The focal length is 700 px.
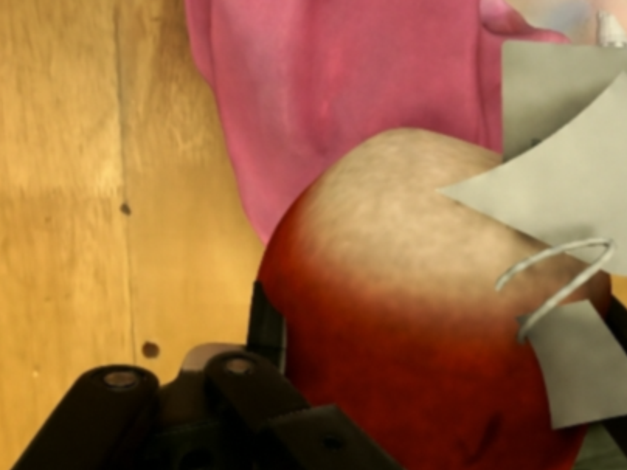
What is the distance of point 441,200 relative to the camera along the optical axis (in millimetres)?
140

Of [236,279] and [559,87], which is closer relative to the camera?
[559,87]

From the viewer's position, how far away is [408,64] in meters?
0.21

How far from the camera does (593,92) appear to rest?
131 millimetres

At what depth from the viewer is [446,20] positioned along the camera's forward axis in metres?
0.21

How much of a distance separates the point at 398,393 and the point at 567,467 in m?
0.04

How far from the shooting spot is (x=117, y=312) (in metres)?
0.36

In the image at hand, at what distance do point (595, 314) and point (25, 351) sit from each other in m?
0.32

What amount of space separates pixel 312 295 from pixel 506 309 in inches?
1.41

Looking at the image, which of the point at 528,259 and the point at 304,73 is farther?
the point at 304,73

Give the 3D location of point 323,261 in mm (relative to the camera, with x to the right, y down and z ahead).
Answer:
(2, 5, 139)

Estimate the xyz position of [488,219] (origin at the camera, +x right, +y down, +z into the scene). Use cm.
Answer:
(3.3, -0.3, 13.7)

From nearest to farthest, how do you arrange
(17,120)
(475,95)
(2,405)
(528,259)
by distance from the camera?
1. (528,259)
2. (475,95)
3. (17,120)
4. (2,405)

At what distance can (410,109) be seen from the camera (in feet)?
0.72

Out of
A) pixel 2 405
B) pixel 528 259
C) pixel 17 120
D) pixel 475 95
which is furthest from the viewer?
pixel 2 405

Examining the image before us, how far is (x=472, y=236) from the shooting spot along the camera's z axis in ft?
0.44

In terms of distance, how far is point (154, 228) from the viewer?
1.127ft

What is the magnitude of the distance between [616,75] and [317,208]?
0.06 m

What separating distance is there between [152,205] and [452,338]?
0.24m

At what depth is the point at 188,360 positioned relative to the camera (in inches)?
5.04

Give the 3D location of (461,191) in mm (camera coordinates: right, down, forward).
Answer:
(29, -9, 138)

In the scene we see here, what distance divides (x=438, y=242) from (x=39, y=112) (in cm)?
25.2

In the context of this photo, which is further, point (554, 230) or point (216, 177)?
point (216, 177)
